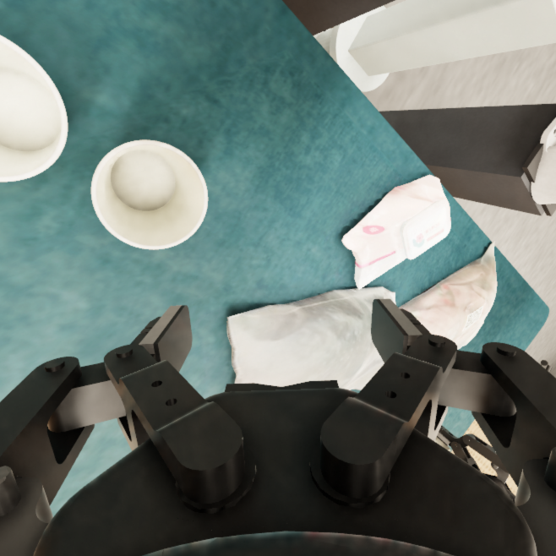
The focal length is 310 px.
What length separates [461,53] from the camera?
1.662 feet

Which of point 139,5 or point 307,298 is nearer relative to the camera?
point 139,5

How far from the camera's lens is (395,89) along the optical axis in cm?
116.0

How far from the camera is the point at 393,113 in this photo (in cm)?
82.8

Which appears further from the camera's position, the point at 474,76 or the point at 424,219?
the point at 474,76

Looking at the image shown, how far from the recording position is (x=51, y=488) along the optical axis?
0.082 metres

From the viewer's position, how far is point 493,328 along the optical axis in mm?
700

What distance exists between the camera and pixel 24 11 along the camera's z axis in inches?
8.18

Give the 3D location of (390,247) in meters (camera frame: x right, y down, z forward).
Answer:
(0.143, -0.039, 0.393)

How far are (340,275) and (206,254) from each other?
0.617ft

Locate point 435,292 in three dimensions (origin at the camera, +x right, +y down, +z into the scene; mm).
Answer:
(263, 24, 519)

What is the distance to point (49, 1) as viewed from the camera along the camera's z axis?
0.211m

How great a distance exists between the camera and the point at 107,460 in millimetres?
384

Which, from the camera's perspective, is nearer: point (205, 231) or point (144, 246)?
point (144, 246)

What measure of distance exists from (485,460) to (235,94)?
1616mm

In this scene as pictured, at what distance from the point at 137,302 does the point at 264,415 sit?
282mm

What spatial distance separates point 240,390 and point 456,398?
0.224ft

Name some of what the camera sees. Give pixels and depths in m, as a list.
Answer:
- white paper cup [151,183]: 0.278 m
